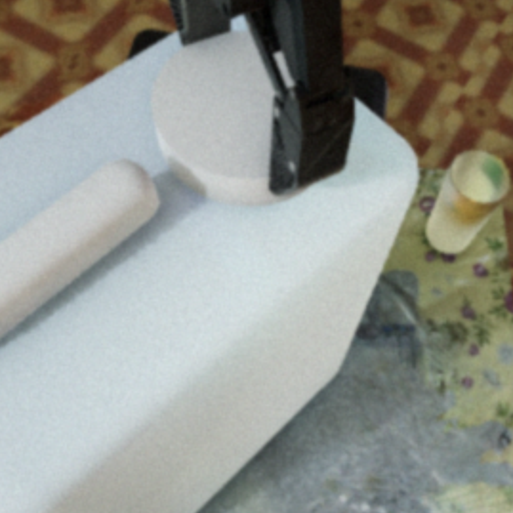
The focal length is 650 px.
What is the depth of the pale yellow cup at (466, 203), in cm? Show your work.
Physical span ≈ 6.1 cm
Edges: (442, 185), (488, 219)
Span in pixels = √((488 - 442)² + (219 - 185)²) = 57 px
Distance from the camera = focal length × physical span / span in pixels = 650 × 6.1 / 57 = 69.6 cm
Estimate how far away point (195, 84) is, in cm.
33.5
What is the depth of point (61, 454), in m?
0.277
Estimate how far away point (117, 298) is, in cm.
30.9
